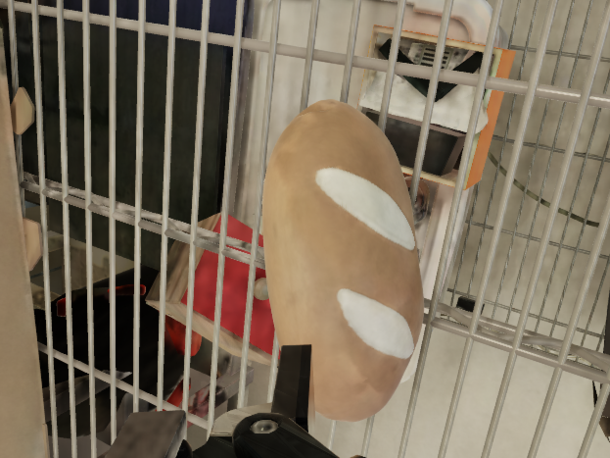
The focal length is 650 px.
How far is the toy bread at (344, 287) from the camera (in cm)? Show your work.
True size ≈ 13.6 cm
Opposite edges: (320, 100), (362, 419)
Size in pixels = √((362 - 320)² + (419 - 100)²) = 322 px
Depth = focal length × true size / size in pixels = 650 × 13.6 / 322 = 27.5 cm
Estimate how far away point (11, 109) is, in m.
0.40
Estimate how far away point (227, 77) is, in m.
0.78
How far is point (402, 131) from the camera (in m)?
0.66
